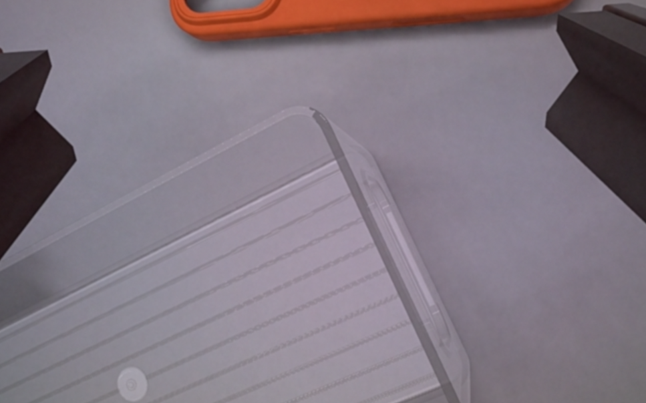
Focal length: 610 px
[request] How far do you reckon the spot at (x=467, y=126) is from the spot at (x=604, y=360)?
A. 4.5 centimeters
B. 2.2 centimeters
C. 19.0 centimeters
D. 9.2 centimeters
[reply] D. 9.2 centimeters
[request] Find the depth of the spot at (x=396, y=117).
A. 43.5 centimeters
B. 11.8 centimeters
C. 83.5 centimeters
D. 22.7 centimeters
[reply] D. 22.7 centimeters
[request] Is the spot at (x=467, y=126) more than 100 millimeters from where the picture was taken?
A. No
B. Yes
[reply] B. Yes
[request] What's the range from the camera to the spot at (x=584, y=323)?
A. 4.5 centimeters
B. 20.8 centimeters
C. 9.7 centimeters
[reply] B. 20.8 centimeters
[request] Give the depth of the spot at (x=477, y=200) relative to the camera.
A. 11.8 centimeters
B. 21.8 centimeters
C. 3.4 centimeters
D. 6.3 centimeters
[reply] B. 21.8 centimeters
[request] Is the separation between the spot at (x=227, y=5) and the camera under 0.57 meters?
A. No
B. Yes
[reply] B. Yes
